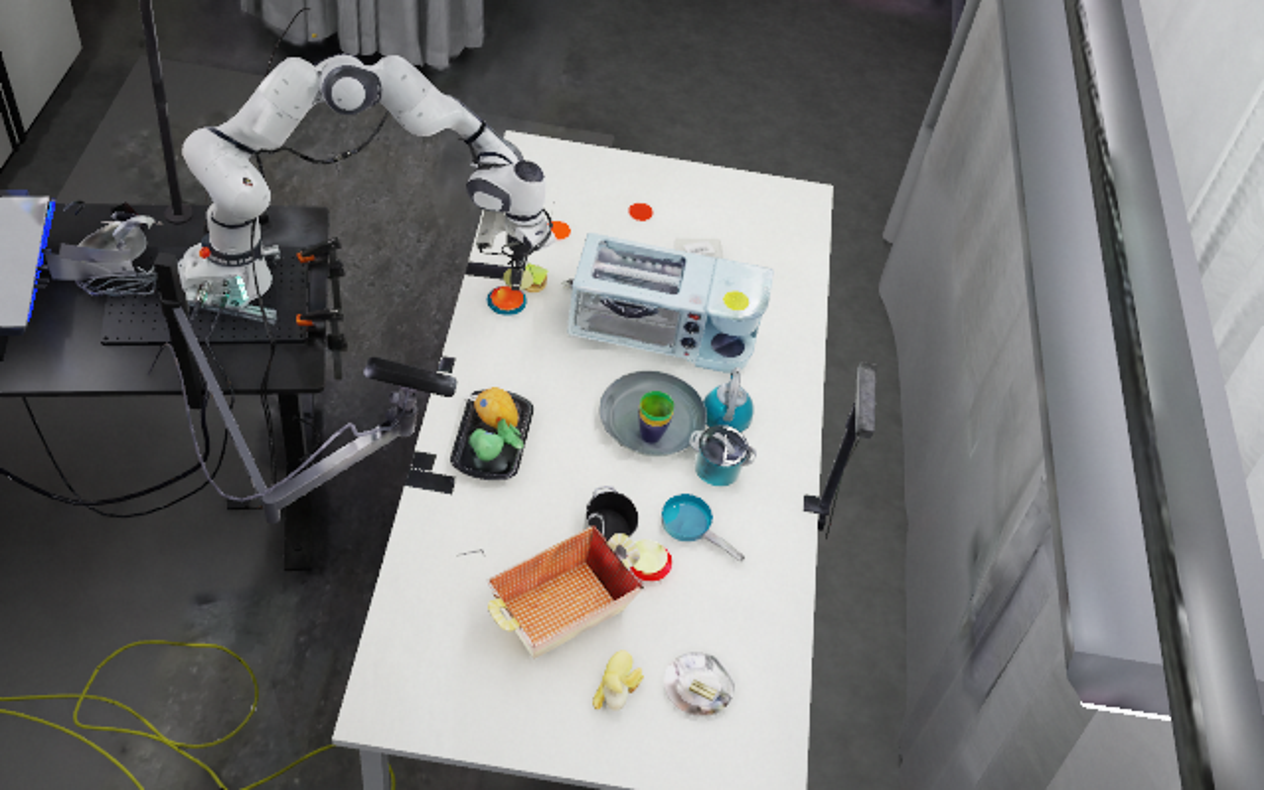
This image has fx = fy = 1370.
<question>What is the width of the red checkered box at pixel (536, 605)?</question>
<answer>~0.6 ft</answer>
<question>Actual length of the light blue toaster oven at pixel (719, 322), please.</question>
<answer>~1.5 ft</answer>
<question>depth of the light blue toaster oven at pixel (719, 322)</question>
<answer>~10.5 ft</answer>
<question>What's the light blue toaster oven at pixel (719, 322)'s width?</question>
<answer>~0.8 ft</answer>
